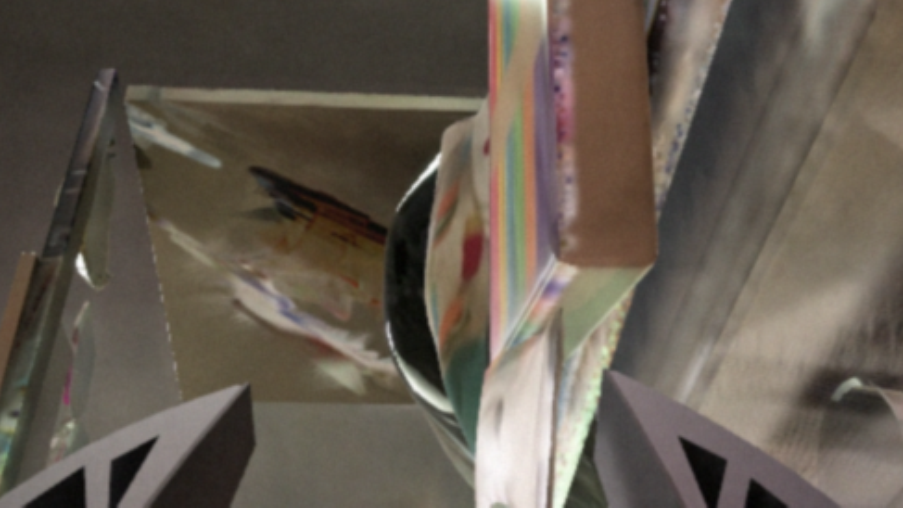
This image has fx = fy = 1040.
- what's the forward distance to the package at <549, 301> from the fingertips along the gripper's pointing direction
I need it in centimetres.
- 5.5 centimetres more.
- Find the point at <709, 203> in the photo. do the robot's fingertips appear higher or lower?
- In the photo, the robot's fingertips appear lower than the point at <709, 203>.
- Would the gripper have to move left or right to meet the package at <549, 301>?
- Right for the package at <549, 301>.
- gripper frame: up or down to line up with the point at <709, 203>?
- You'd move down.
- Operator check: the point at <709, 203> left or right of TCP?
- The answer is right.
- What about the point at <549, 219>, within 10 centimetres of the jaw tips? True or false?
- true
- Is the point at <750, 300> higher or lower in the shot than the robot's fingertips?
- In the shot, the point at <750, 300> appears higher than the robot's fingertips.
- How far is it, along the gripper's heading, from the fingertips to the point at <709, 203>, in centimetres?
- Approx. 11.9 centimetres.
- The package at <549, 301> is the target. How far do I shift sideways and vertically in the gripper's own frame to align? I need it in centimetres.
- Move 2.3 centimetres right and 1.5 centimetres down.
